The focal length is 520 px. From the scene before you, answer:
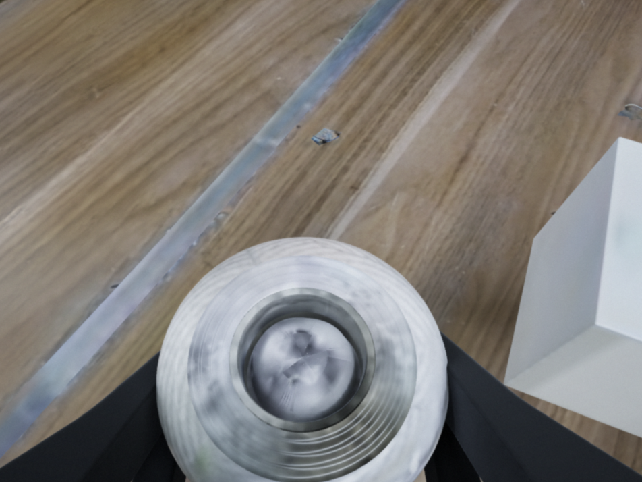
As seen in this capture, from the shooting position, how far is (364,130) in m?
0.365

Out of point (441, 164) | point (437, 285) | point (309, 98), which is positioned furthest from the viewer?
point (309, 98)

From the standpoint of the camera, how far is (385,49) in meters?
0.405

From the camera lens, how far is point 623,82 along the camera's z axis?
396 millimetres

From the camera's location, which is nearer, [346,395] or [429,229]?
[346,395]

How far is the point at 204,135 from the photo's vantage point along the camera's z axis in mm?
358

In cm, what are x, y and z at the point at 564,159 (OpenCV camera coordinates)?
(16.8, -5.6, 35.9)

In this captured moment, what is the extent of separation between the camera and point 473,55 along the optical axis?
405 millimetres

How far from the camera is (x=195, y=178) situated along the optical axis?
1.118 feet

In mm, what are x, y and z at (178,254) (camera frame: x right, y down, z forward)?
(-87, 8, 314)

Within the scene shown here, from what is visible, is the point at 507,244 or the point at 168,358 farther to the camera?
the point at 507,244

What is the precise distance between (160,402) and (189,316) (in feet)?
0.046

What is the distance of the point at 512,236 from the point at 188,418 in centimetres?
28.9

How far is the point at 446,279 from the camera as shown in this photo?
1.024 feet

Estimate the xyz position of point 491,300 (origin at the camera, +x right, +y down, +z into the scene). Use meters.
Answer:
(0.101, 0.035, 0.307)

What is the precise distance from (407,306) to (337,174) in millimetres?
266

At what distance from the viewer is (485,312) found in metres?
0.303

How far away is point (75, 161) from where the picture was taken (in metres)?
0.344

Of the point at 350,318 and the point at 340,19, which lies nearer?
the point at 350,318

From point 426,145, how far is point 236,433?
1.025ft

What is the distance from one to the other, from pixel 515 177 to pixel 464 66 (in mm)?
106

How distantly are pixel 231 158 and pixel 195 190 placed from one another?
3.4 cm

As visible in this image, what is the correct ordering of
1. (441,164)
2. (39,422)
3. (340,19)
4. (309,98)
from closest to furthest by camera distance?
1. (39,422)
2. (441,164)
3. (309,98)
4. (340,19)
